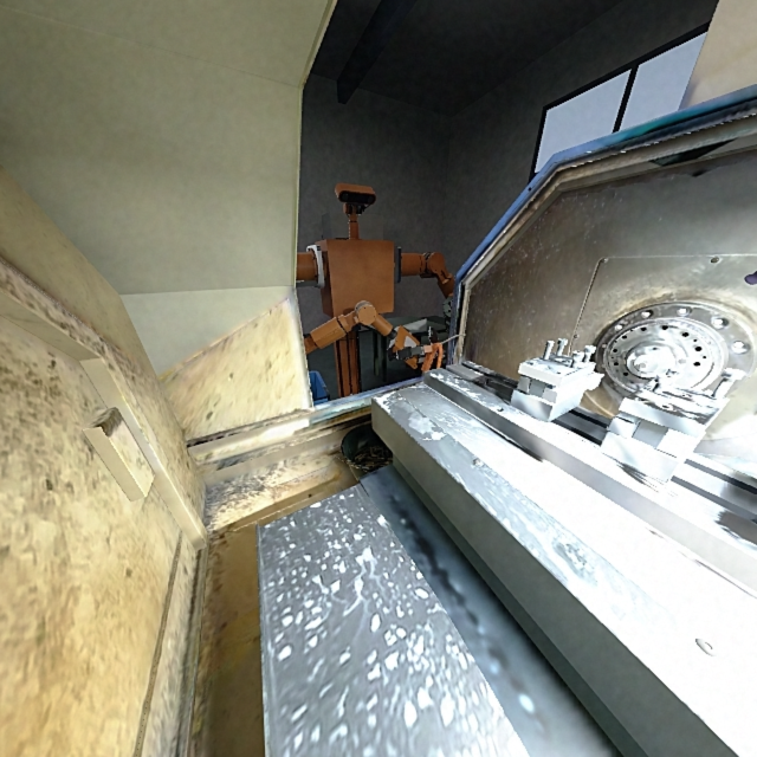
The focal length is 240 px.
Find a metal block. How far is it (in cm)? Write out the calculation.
Location: (667, 438)
Opposite edges: (635, 467), (683, 386)
Size in pixels = √((683 - 635)² + (467 - 386)²) = 94 px
Actual size ≈ 11.6 cm
Depth = focal length · actual size / size in pixels = 240 · 11.6 / 94 = 29.6 cm
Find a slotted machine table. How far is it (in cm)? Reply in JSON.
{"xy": [723, 498], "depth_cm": 24.1}
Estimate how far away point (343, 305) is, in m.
1.021
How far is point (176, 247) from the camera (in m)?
0.406
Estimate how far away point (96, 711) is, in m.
0.219
